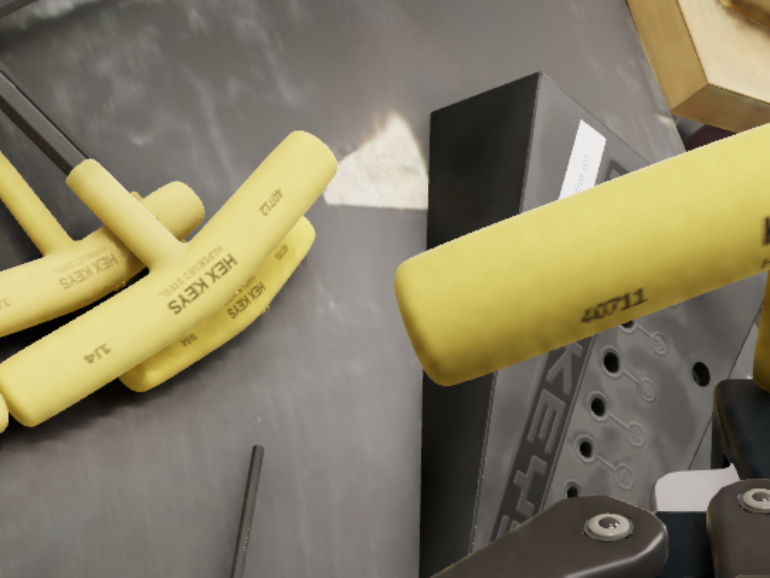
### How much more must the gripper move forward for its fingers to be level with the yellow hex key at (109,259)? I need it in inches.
4.1 inches.

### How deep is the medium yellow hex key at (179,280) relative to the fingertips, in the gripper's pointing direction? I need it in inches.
3.8 inches.

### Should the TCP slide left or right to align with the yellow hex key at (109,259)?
Left.

